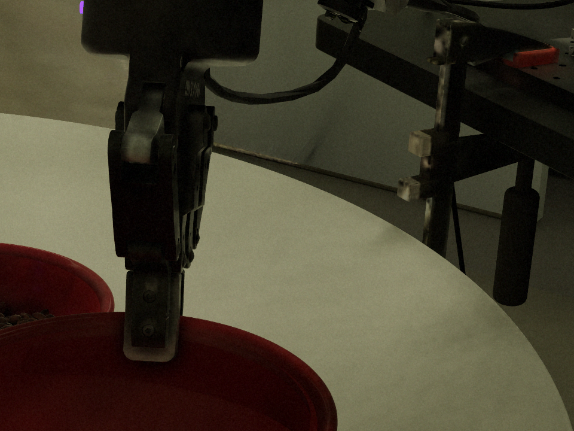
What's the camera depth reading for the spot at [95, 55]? Relative to the camera, the spot at [95, 55] sits at a depth of 62cm.
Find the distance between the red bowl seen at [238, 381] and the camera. The red bowl seen at [238, 381] is at a depth of 62cm.
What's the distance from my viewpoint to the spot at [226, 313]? The distance from the camera to the spot at [226, 313] is 91cm.
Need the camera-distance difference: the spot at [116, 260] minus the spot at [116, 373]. With the spot at [116, 373] set to zero depth, the spot at [116, 260] sits at 34cm.
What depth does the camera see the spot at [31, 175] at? From where the picture was taken, the spot at [31, 175] is about 110cm away.
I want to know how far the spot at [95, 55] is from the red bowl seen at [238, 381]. Taking depth into account, the spot at [95, 55] and the red bowl seen at [238, 381] are 15cm apart.
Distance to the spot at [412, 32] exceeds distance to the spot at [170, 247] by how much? The range offset of the spot at [412, 32] beyond the spot at [170, 247] is 58cm.
